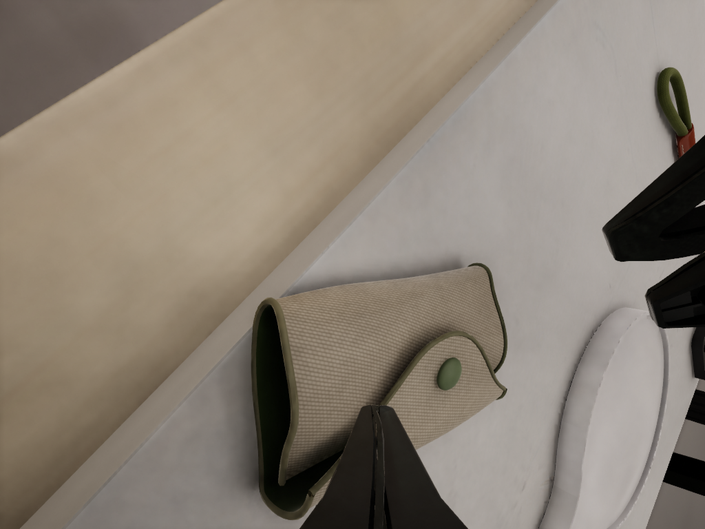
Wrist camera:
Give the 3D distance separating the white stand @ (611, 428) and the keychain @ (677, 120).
24.4 centimeters
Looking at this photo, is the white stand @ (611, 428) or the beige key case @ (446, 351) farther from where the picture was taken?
the white stand
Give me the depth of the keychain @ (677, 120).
33.8 centimeters
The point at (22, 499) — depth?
11.6 centimeters
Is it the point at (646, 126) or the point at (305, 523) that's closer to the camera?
the point at (305, 523)
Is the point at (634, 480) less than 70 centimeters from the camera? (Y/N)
Y
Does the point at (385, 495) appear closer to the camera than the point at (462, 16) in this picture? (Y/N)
Y
